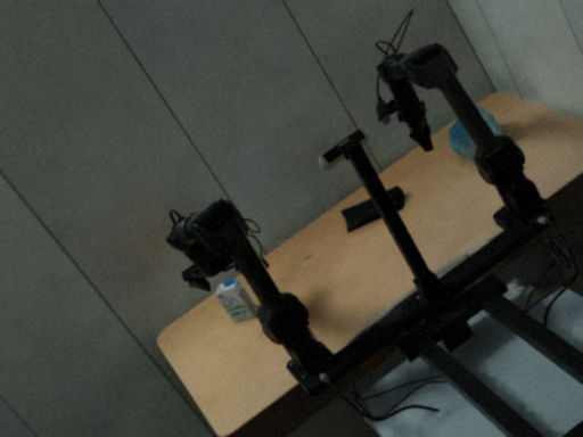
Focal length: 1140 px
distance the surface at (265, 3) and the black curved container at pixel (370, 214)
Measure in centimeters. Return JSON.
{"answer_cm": 62}
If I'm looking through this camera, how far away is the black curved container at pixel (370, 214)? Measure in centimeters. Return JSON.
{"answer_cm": 302}
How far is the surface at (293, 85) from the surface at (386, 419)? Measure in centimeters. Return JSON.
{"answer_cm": 99}
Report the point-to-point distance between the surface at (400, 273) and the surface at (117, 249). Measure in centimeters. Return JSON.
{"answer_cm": 77}
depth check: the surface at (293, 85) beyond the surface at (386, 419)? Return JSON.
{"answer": true}
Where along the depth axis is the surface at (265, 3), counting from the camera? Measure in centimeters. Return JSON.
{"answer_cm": 296}
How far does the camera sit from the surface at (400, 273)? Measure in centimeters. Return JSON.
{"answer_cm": 276}
